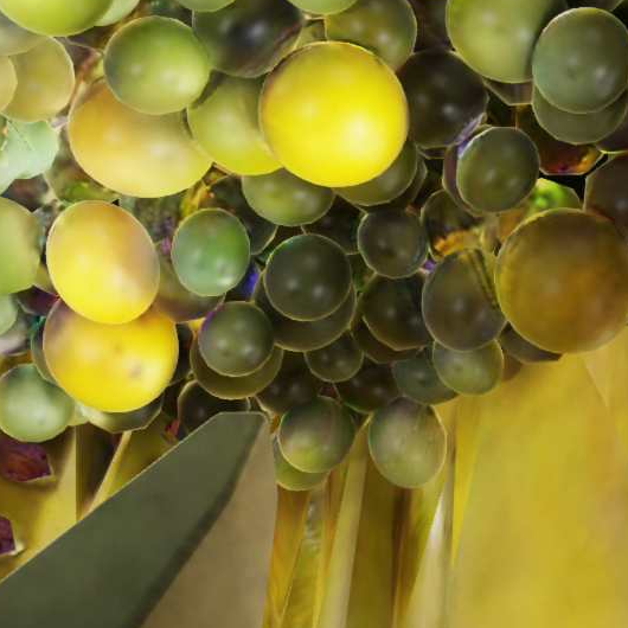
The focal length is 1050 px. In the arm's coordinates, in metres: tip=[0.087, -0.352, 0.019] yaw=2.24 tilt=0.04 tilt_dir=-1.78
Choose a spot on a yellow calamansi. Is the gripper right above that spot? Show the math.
Yellow calamansi: at (338, 139)
Where the gripper would land: (492, 21)
Error right in the picture ~ -0.026 m
Error up in the picture ~ -0.019 m
Picture right, in the arm's axes = (cos(yaw), sin(yaw)) = (cos(2.24), sin(2.24)) = (-0.620, 0.784)
Picture up, in the arm's axes = (-sin(yaw), cos(yaw)) = (-0.784, -0.620)
Move = error right * picture right + error up * picture up = -0.026 * (-0.620, 0.784) + (-0.019) * (-0.784, -0.620) = (0.031, -0.009) m
Goal = tip + move = (0.087, -0.352) + (0.031, -0.009) = (0.118, -0.361) m
Length of the move = sqrt(0.031**2 + (-0.009)**2) = 0.032 m
Lined up (within 0.02 m)? 0.032 >= 0.02, so no
